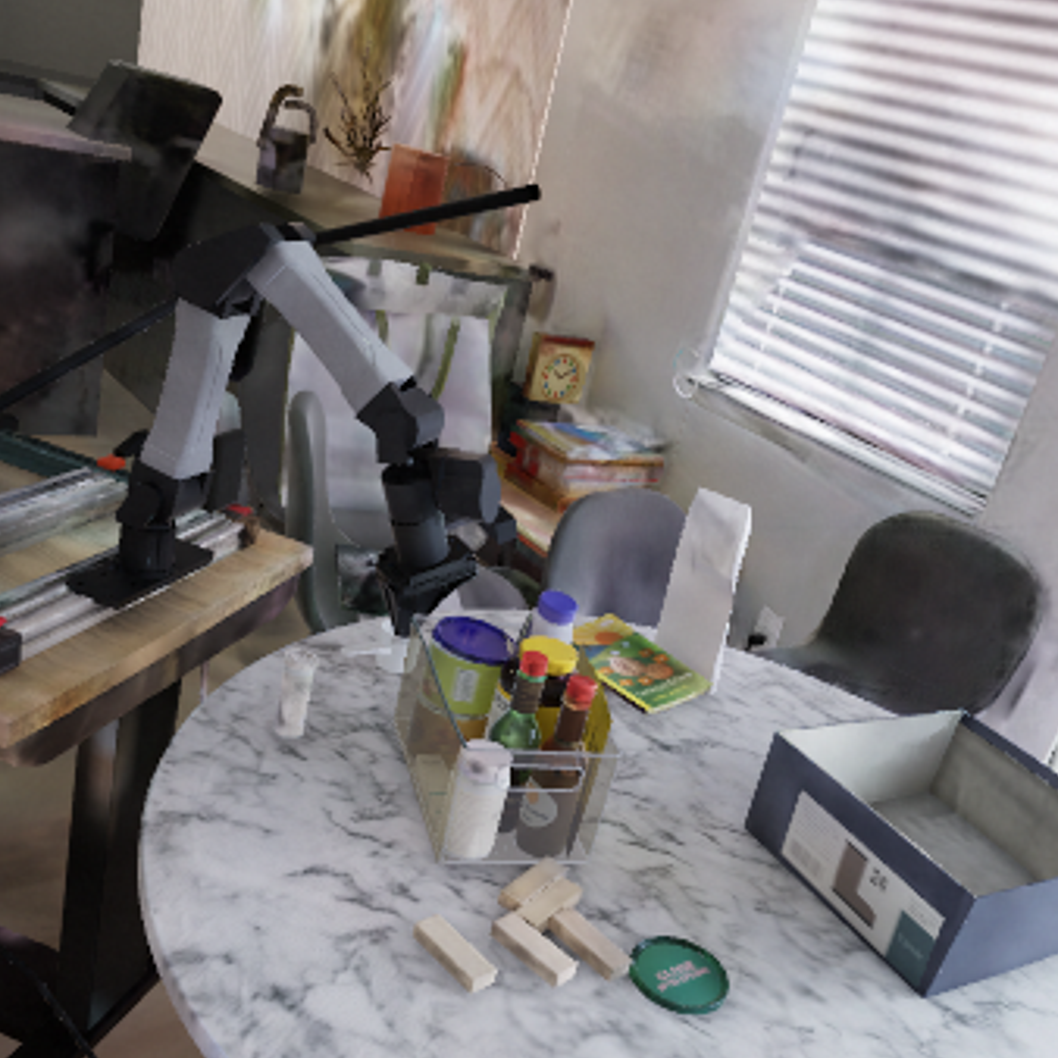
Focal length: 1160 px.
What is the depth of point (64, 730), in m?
1.225
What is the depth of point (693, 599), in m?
1.509
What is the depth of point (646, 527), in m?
2.058
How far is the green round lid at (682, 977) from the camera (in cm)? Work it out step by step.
Physical size ~ 8.6 cm
Edges: (632, 952), (725, 999)
Size in the image = sqrt((725 - 632)**2 + (999 - 952)**2) = 104 px
Distance = focal length * physical size / size in the image = 1160 * 8.6 / 104 = 95.9 cm
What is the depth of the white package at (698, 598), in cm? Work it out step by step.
Physical size ~ 22.6 cm
Edges: (685, 664), (720, 495)
Size in the image = sqrt((720 - 685)**2 + (664 - 495)**2) = 173 px
Distance = focal length * physical size / size in the image = 1160 * 22.6 / 173 = 151.5 cm
